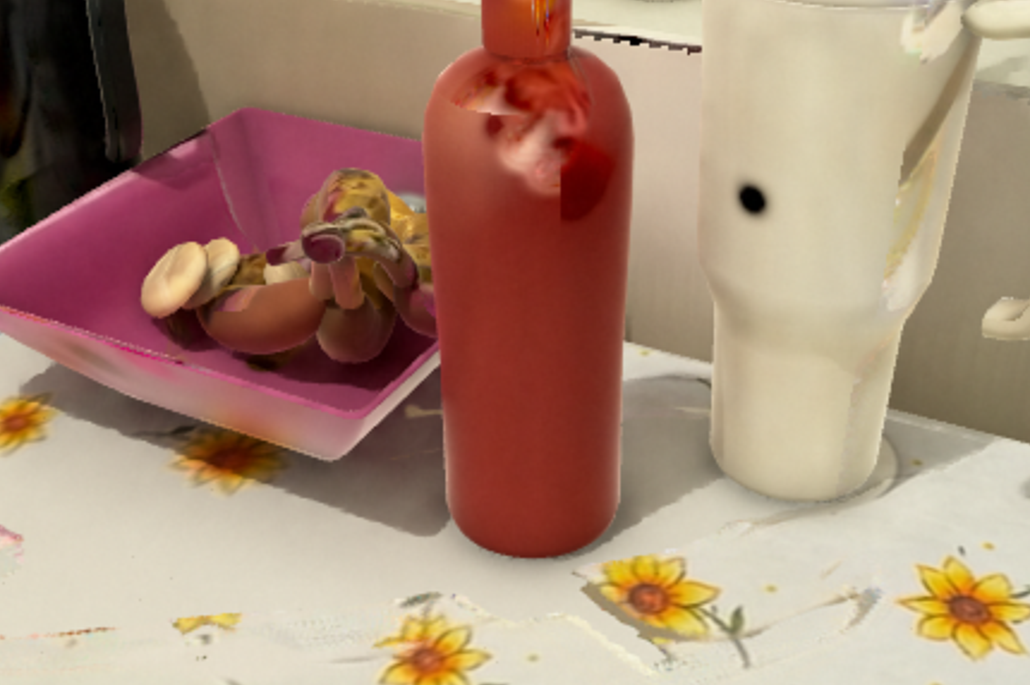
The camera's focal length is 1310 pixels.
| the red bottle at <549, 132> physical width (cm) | 7.3 |
